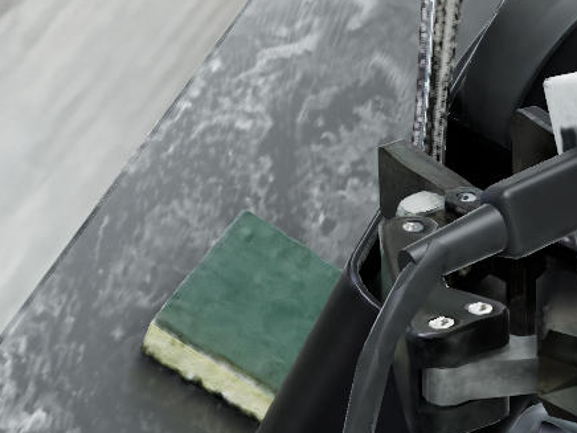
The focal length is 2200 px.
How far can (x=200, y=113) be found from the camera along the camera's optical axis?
87.1cm

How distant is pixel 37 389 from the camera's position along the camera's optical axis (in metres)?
0.73

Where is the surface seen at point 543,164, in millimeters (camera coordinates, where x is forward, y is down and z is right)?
(376, -9, 43)

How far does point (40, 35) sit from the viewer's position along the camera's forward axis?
233.3 centimetres

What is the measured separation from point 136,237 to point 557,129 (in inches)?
17.01

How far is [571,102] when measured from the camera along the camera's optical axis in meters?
0.38

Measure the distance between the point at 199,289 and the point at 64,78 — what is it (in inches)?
61.05

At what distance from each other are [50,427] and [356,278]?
179 millimetres

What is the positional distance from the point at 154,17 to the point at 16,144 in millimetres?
309

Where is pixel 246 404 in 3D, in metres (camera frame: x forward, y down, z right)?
(0.751, 0.064, -0.014)

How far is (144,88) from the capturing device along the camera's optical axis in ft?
7.67

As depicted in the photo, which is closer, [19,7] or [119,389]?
[119,389]

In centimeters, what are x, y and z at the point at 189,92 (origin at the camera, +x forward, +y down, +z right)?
(87.8, -5.0, -3.9)

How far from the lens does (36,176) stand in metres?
2.17

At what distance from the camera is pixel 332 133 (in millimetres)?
895

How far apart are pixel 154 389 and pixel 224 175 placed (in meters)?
0.12

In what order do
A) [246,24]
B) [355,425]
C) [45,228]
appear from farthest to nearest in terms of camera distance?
[45,228]
[246,24]
[355,425]

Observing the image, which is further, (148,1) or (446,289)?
(148,1)

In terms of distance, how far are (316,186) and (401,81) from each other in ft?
0.31

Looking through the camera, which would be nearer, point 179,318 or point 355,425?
point 355,425

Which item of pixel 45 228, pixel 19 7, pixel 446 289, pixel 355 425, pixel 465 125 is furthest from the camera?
pixel 19 7

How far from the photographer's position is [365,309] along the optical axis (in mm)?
575

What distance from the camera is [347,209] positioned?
0.86 metres
